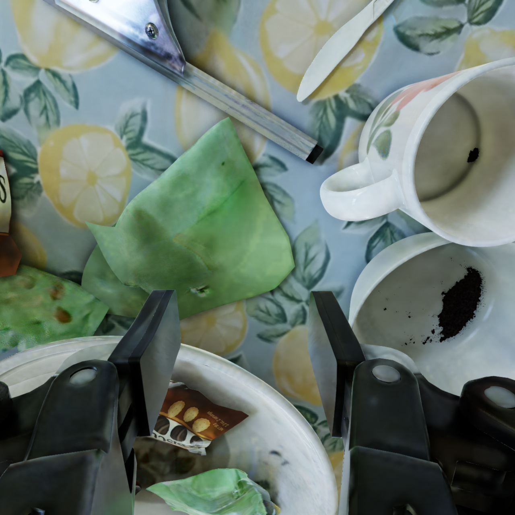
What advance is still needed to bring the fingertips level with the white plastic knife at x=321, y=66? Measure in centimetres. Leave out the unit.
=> 16.2
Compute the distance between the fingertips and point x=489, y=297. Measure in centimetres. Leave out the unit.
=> 25.1
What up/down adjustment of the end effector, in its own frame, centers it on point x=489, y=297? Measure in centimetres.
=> down: 7.4
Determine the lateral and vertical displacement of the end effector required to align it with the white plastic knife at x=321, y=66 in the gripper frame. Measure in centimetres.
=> right: 4.6 / up: 9.1
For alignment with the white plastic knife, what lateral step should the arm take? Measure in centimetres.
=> right: 4.6
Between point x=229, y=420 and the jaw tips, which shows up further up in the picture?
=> The jaw tips
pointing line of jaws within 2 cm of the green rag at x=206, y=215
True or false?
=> False
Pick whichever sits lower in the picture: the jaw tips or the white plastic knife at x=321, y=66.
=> The jaw tips
